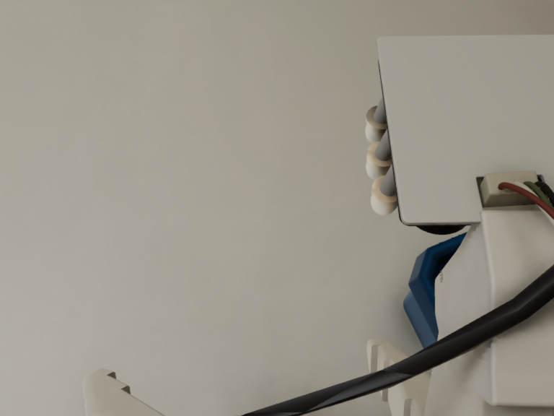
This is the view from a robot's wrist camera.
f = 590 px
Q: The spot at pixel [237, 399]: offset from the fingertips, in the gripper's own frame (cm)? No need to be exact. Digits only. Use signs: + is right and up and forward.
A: -3, -5, 5
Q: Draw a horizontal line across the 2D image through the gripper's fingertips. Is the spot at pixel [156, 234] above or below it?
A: Above.
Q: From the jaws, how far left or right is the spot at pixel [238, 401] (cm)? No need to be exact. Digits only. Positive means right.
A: -3
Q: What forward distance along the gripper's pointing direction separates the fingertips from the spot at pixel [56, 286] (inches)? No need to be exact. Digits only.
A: 3
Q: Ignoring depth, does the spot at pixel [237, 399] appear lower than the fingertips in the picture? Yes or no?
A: Yes.
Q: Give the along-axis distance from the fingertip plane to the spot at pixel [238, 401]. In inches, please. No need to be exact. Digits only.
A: 2
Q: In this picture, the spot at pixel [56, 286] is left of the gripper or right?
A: left
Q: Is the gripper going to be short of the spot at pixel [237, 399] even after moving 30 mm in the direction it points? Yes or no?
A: Yes.
